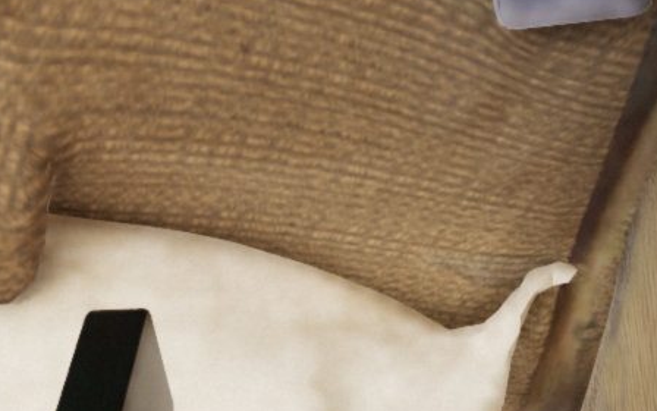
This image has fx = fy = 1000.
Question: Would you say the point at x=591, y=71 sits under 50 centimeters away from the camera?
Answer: yes

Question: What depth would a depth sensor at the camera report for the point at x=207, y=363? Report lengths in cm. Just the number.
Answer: 28.9

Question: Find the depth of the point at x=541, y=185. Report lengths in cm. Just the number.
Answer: 30.5

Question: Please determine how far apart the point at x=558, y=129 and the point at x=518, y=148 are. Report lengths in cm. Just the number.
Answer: 1.4

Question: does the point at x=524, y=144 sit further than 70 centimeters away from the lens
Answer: no

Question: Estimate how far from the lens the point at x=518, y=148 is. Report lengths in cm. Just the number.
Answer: 29.3

